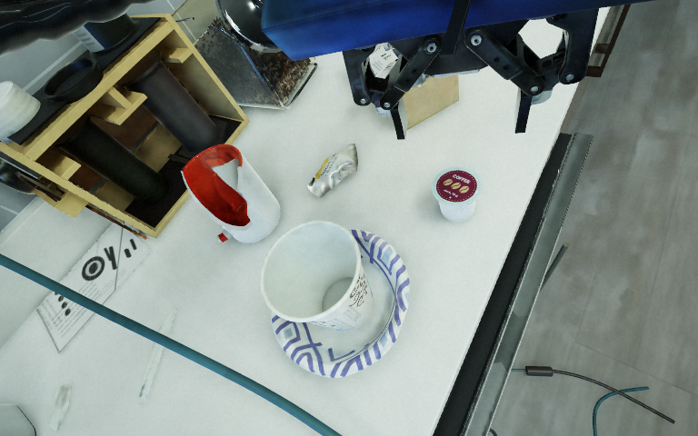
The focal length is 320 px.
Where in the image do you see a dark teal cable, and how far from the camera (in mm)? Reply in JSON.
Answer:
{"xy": [58, 288], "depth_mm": 297}

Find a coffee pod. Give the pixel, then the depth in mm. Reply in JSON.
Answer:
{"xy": [468, 186], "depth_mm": 332}

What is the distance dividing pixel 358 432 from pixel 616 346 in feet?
3.43

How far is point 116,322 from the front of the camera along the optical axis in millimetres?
289

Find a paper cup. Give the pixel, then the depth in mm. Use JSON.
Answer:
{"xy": [302, 270], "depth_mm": 320}

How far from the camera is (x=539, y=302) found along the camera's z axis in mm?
1070

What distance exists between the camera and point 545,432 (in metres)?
0.90

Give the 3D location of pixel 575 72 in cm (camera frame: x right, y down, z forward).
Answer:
(13.7, -8.8, 19.3)

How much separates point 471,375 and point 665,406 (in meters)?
0.95

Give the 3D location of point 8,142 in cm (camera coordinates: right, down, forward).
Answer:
(-40.2, -9.0, 37.8)

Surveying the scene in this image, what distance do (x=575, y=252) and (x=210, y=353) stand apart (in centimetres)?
120.5

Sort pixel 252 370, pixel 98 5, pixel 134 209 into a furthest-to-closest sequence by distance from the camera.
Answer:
pixel 134 209, pixel 252 370, pixel 98 5

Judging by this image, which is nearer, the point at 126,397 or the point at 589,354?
the point at 126,397

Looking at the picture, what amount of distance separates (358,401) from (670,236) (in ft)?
4.24

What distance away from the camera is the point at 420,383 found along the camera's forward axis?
0.973 ft

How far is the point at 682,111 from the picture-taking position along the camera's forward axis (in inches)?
49.21

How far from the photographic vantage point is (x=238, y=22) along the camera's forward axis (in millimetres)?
436

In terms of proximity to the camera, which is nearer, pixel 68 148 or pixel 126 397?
pixel 126 397

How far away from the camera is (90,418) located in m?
0.38

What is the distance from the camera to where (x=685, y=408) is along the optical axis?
0.84 meters
